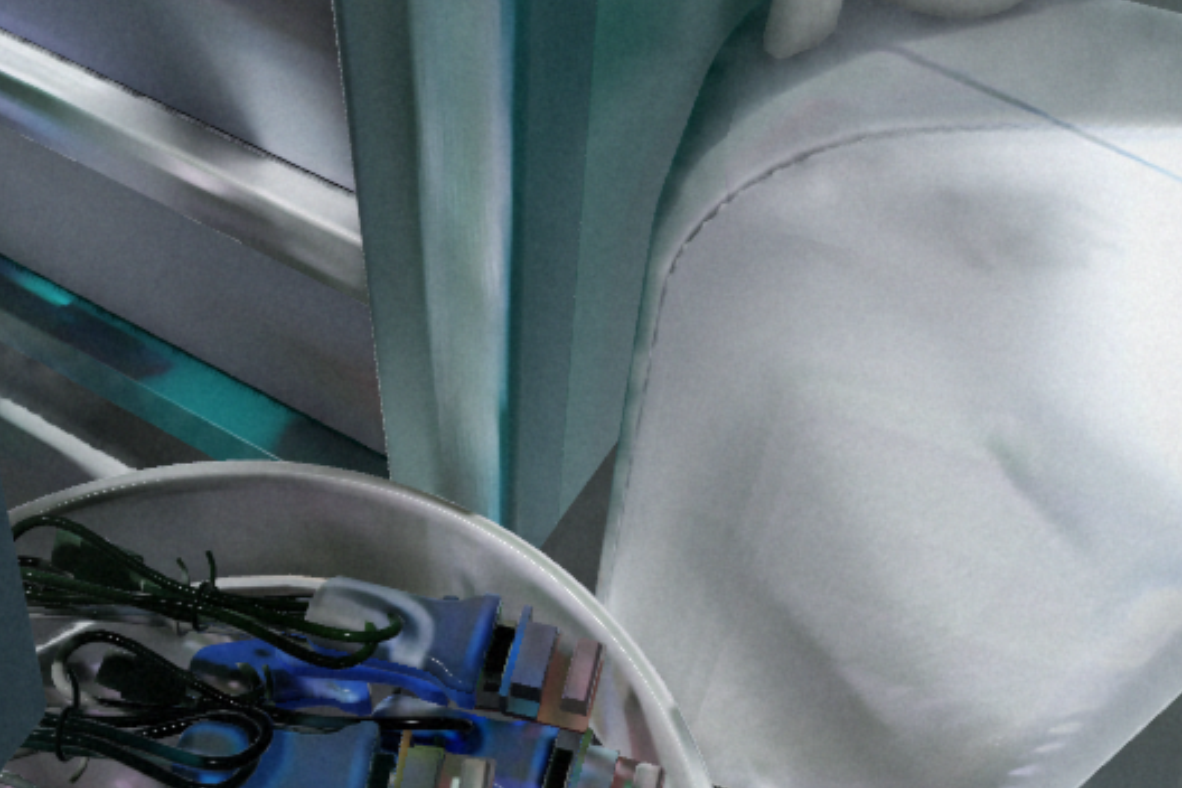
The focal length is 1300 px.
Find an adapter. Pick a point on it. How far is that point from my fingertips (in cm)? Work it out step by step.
Where the fingertips would meet: at (638, 588), depth: about 7.9 cm
Adapter: at (466, 632), depth: about 37.9 cm
Ahead = object depth - fingertip depth = 37.9 - 7.9 = 30.0 cm
Right of the fingertips: about -2.5 cm
Down from the fingertips: about 1.4 cm
Distance = sqrt(ahead^2 + right^2 + down^2) = sqrt(30.0^2 + (-2.5)^2 + 1.4^2) = 30.1 cm
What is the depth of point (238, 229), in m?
0.469
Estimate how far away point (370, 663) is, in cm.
38.2
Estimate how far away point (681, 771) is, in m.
0.374
